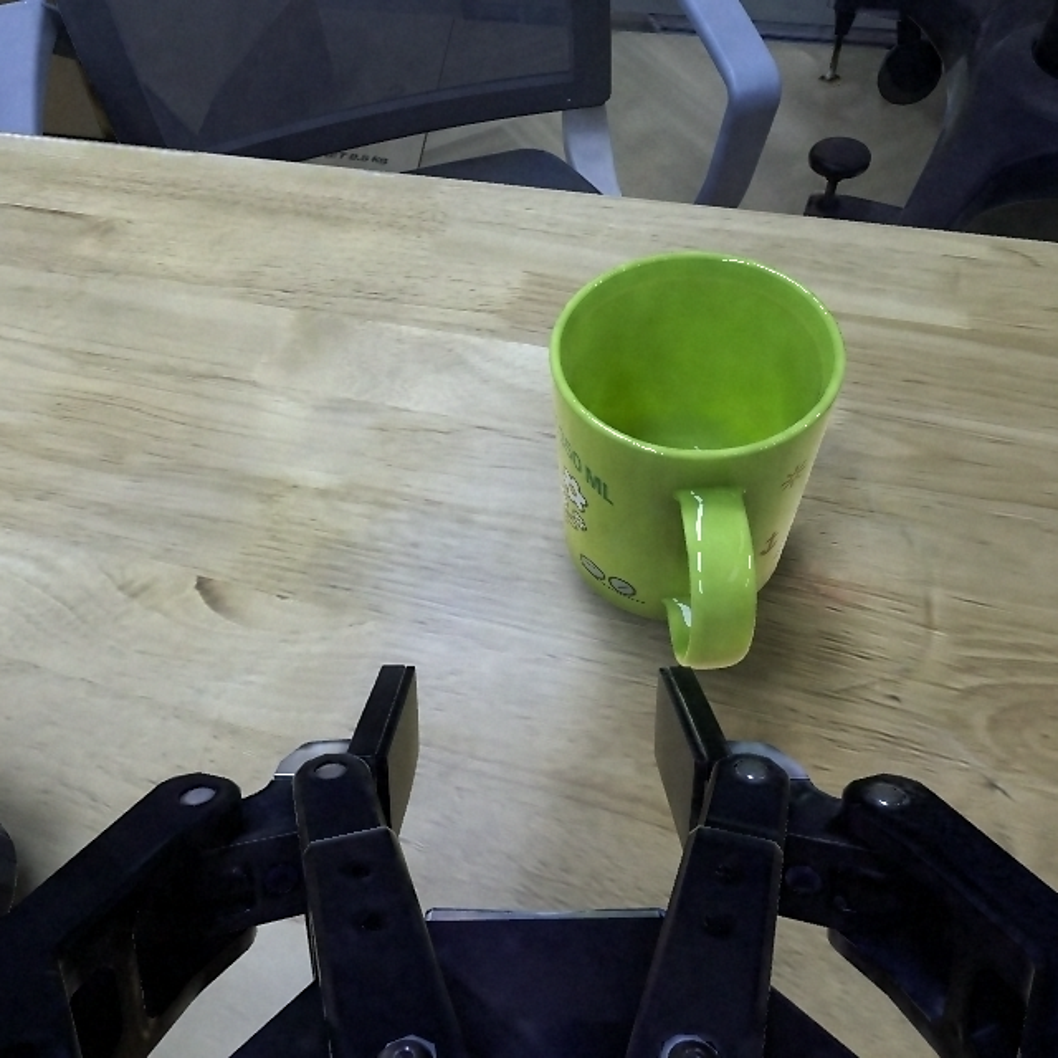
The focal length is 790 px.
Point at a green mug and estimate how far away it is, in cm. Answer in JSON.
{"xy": [662, 410], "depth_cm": 31.0}
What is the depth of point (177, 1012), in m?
0.11
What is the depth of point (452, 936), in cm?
9.5
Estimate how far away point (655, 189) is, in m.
1.56
